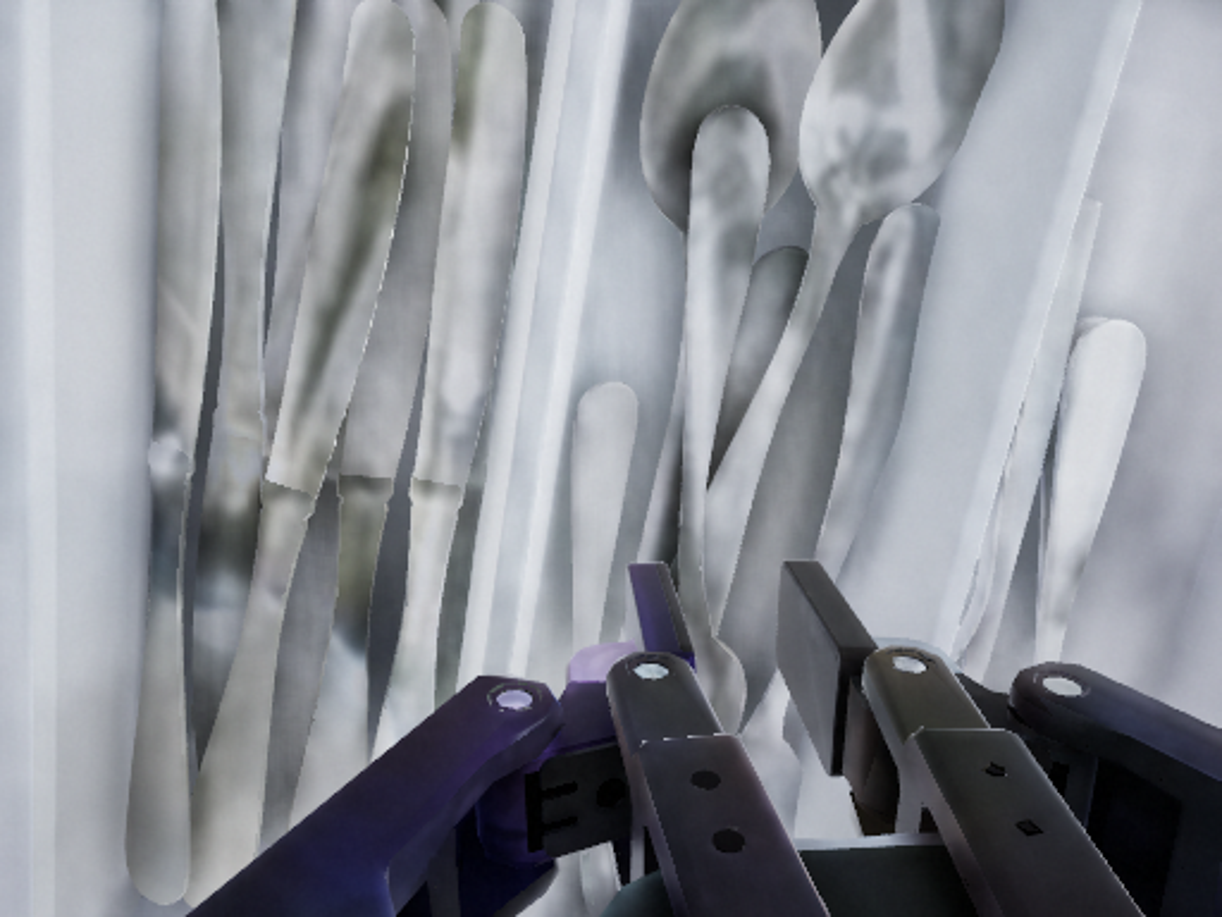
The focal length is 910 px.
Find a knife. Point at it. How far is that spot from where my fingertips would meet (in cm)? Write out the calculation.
Where the fingertips would meet: at (719, 610), depth ≈ 17.0 cm
Knife: at (447, 404), depth ≈ 20.5 cm
Ahead = object depth − fingertip depth = 20.5 − 17.0 = 3.5 cm
Right of the fingertips ≈ -5.7 cm
Down from the fingertips ≈ -4.1 cm
Straight-line distance = √(ahead² + right² + down²) = √(3.5² + (-5.7)² + (-4.1)²) = 7.8 cm
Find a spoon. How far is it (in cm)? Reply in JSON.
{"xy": [731, 130], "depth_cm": 19.0}
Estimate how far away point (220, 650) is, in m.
0.218
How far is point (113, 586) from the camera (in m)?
0.203
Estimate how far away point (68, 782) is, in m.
0.198
